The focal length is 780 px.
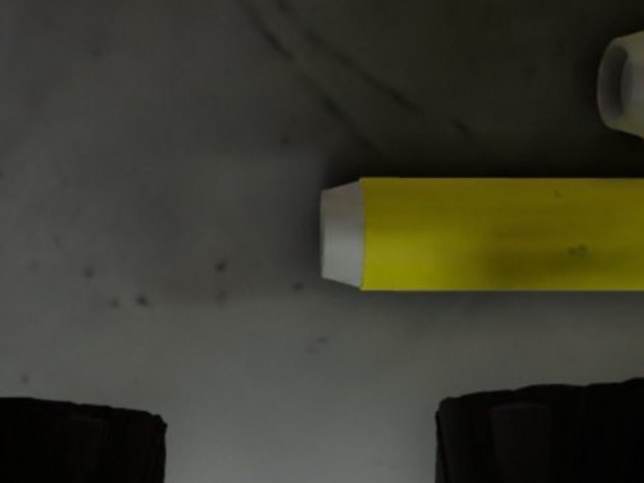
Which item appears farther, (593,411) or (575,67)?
(575,67)

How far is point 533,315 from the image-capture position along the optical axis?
0.117 meters

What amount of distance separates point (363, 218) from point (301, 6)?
0.107ft

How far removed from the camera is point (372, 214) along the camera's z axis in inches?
3.88

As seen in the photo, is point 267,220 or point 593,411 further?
point 267,220

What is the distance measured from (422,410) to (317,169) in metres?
0.040

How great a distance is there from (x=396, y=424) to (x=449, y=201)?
0.125ft

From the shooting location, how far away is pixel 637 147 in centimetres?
11.3

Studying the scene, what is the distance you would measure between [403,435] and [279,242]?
0.035 metres

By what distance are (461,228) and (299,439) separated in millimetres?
43

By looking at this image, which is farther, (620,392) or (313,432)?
(313,432)

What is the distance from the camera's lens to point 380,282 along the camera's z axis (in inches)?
4.00

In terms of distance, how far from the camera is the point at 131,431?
2.69 inches

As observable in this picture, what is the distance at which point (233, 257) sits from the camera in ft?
0.373

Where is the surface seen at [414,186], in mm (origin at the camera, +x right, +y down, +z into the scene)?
(12, -7, 101)

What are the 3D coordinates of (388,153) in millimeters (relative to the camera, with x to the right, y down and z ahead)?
(10, -13, 112)

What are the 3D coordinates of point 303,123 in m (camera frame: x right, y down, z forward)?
(-0.003, -0.017, 0.111)

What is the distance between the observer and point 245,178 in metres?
0.112

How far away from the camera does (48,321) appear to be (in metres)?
0.114

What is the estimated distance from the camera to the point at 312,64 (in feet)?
0.360
